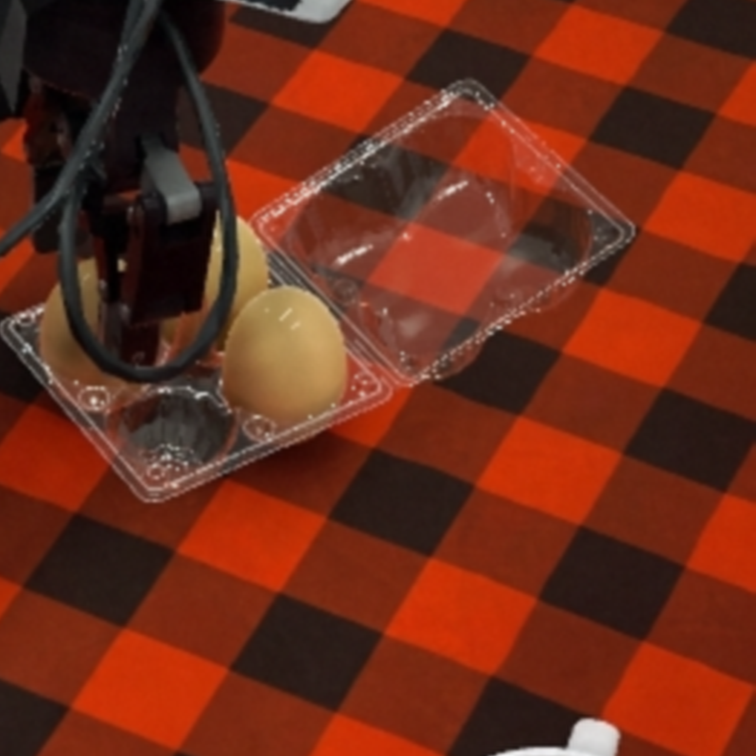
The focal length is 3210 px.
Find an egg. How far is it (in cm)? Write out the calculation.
Position in the image: (281, 336)
Edges: (284, 286), (284, 420)
Apparent span = 420 - 286 = 134 px
Actual span ≈ 4.8 cm
Distance = focal length · actual span / apparent span = 3210 · 4.8 / 134 = 115.0 cm
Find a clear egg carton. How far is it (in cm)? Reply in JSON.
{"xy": [471, 171], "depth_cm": 125.6}
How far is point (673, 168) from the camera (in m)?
1.296
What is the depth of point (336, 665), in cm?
111.3
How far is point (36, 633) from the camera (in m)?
1.122
